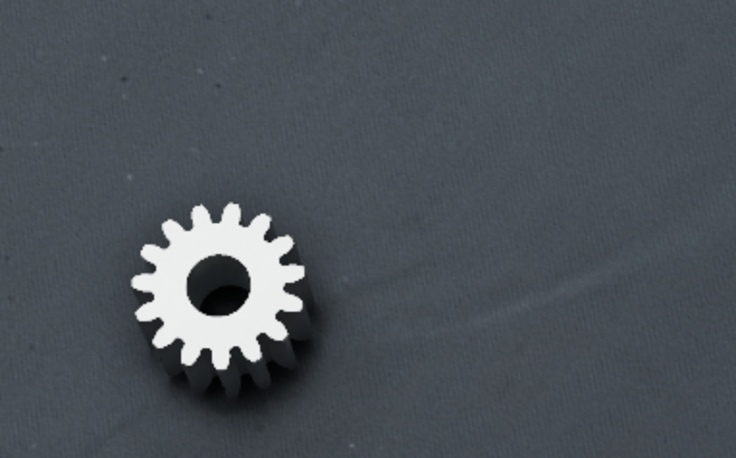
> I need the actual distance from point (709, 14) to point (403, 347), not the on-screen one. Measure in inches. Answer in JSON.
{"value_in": 4.5}
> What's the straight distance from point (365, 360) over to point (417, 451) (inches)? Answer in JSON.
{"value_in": 1.0}
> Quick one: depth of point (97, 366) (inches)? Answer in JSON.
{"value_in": 30.0}
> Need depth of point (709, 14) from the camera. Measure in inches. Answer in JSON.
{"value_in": 30.8}
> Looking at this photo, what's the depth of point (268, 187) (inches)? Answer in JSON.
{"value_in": 30.5}
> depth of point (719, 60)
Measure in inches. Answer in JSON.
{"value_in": 30.6}
